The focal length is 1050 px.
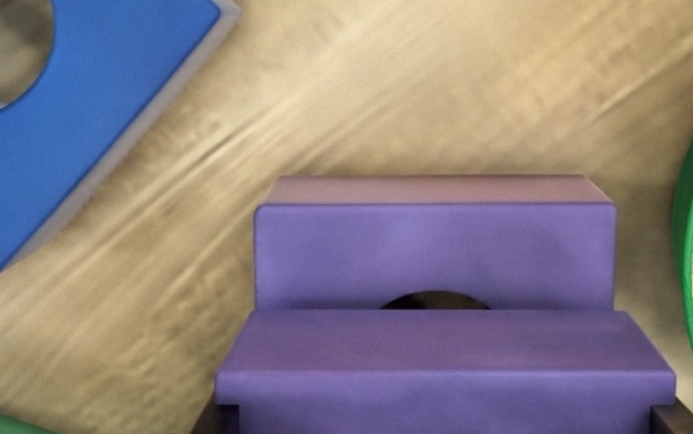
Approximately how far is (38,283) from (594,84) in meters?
0.14

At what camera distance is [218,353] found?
0.27 m

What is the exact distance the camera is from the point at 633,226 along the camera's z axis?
10.05 inches

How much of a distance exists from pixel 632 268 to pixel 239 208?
0.322ft

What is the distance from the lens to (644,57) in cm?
24.8

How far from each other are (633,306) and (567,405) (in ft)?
0.31

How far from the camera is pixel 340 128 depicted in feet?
0.83

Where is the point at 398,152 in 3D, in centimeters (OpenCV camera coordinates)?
(1.3, -1.6, 25.4)

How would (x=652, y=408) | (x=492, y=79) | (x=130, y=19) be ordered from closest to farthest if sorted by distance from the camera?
(x=652, y=408) < (x=130, y=19) < (x=492, y=79)

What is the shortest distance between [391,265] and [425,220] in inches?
0.47

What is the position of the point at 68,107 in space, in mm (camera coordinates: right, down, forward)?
(-57, -22, 217)

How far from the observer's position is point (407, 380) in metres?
0.17

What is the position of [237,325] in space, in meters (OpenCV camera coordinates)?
(-0.027, 0.027, 0.264)

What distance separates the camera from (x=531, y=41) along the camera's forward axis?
0.815 feet

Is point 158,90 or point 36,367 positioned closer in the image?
point 158,90

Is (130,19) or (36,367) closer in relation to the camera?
(130,19)

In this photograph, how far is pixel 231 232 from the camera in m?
0.26

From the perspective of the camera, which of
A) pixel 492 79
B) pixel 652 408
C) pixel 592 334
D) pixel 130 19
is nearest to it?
pixel 652 408

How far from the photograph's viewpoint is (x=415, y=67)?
0.25 meters

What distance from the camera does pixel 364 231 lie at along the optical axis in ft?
0.72

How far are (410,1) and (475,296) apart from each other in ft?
0.24

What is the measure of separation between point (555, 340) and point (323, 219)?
5.7 centimetres

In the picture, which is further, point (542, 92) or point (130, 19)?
point (542, 92)
